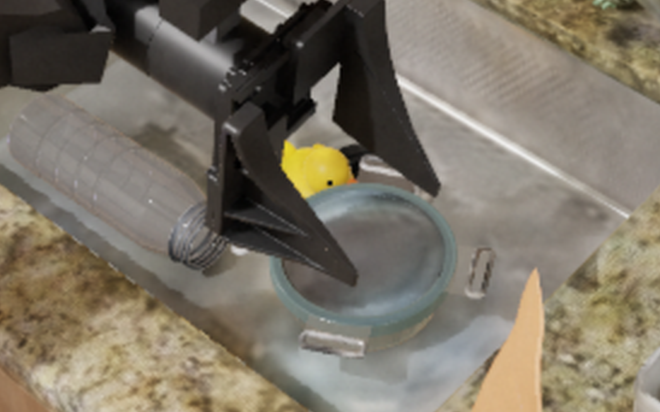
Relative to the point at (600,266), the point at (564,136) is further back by 0.8 ft.
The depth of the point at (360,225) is 4.0 ft.
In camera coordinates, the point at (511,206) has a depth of 4.3 ft.
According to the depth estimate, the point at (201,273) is 4.1 ft from the camera.
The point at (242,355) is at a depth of 3.9 ft.
